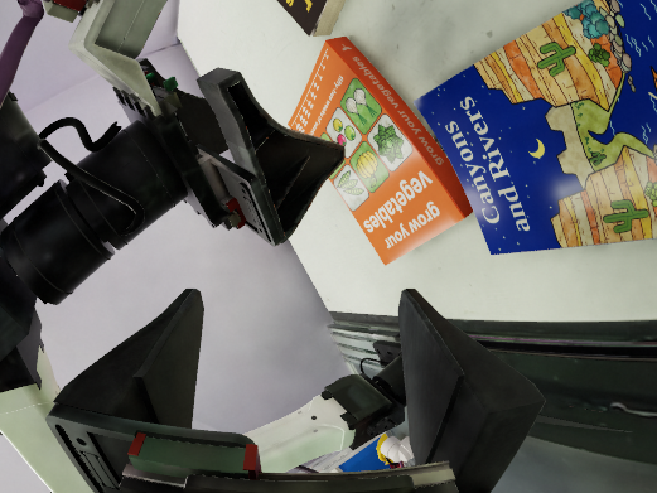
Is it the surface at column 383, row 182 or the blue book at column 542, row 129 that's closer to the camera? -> The blue book at column 542, row 129.
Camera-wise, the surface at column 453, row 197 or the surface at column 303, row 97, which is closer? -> The surface at column 453, row 197.
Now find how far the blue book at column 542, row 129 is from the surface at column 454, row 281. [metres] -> About 0.199m.
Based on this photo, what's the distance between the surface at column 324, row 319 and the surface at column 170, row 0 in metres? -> About 0.754m.
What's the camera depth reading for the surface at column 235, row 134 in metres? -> About 0.143m.
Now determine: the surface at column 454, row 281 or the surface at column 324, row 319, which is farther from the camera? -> The surface at column 324, row 319.
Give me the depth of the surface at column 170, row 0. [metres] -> About 0.521m.
